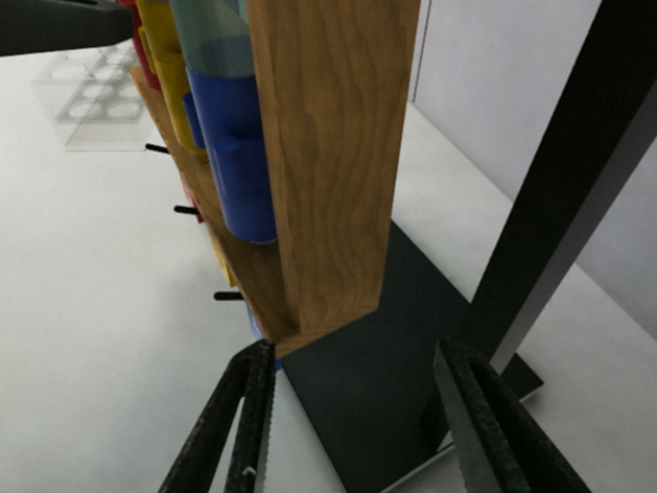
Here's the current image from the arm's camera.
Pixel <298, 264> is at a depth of 119 mm.
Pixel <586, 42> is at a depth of 85 mm.
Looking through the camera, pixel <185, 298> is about 311 mm away.
